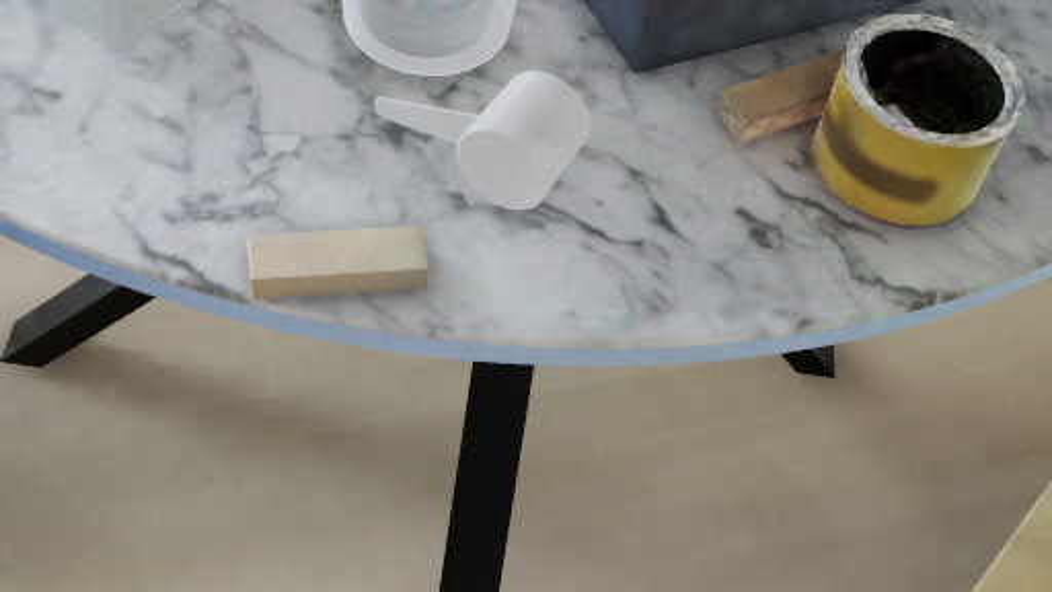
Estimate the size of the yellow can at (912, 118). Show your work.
Physical size ≈ 10.4 cm
Edges: (864, 217), (960, 24)
Size in pixels = √((960 - 864)² + (217 - 24)²) = 216 px
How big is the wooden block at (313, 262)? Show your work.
Physical size ≈ 7.7 cm
Edges: (248, 267), (427, 256)
Size in pixels = √((427 - 248)² + (267 - 256)²) = 179 px
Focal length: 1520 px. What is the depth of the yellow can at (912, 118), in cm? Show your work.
Distance from the camera = focal length × physical size / size in pixels = 1520 × 10.4 / 216 = 73.2 cm
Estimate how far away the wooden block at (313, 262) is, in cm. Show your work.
Distance from the camera = focal length × physical size / size in pixels = 1520 × 7.7 / 179 = 65.4 cm
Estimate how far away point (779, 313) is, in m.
0.687
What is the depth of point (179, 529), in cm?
141.0
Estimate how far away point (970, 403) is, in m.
1.604
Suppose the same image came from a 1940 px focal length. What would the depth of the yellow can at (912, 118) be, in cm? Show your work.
Distance from the camera = focal length × physical size / size in pixels = 1940 × 10.4 / 216 = 93.4 cm
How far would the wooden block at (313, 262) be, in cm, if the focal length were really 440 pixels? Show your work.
Distance from the camera = focal length × physical size / size in pixels = 440 × 7.7 / 179 = 18.9 cm
